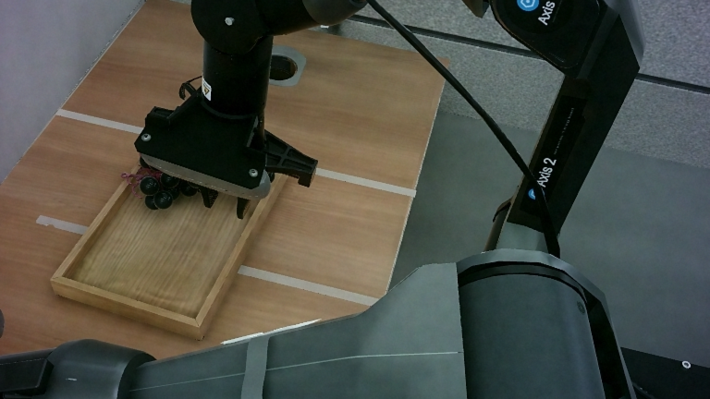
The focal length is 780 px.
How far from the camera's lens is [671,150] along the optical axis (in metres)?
1.111

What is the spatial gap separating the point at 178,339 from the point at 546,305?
1.777ft

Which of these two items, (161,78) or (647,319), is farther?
(647,319)

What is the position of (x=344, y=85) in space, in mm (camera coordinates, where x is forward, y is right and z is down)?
(1032, -14, -151)

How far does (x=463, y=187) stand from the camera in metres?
1.269

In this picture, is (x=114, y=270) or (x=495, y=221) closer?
(x=495, y=221)

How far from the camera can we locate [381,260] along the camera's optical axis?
83.9cm

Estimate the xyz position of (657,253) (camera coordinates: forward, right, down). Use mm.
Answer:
(1274, 495, 88)

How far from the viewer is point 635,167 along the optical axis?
1.155 m

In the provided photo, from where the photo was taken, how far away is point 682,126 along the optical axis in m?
1.078

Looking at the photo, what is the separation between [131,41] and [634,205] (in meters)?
0.786

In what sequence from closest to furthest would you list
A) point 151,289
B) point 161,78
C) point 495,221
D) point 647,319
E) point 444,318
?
point 444,318 < point 495,221 < point 151,289 < point 161,78 < point 647,319

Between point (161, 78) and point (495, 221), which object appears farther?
point (161, 78)

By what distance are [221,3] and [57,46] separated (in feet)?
1.390

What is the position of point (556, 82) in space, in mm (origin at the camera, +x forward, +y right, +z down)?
(1074, 277, -161)

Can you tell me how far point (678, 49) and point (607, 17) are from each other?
600 mm

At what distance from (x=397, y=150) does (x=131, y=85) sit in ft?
1.155

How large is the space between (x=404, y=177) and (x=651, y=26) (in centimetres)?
37.3

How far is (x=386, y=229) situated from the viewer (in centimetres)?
86.9

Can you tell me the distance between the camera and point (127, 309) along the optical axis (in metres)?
0.753

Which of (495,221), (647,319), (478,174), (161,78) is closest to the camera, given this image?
(495,221)

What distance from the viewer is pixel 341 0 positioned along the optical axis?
0.550 m

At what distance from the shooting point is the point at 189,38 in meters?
1.074
